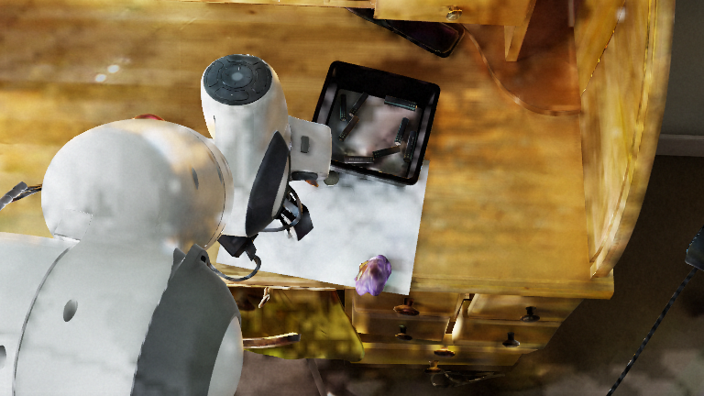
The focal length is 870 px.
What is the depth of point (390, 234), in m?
1.27
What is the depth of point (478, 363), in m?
1.84
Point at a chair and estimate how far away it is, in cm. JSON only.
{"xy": [276, 340], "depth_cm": 118.1}
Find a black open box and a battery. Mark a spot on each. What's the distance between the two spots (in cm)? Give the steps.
Black open box: at (395, 170), depth ≈ 130.8 cm
Battery: at (410, 106), depth ≈ 133.9 cm
Gap across the image ≈ 10.2 cm
Depth gap = 133.9 - 130.8 = 3.1 cm
Distance = sqrt(gap across the image^2 + depth gap^2) = sqrt(10.2^2 + 3.1^2) = 10.7 cm
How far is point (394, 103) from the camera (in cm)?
134.2
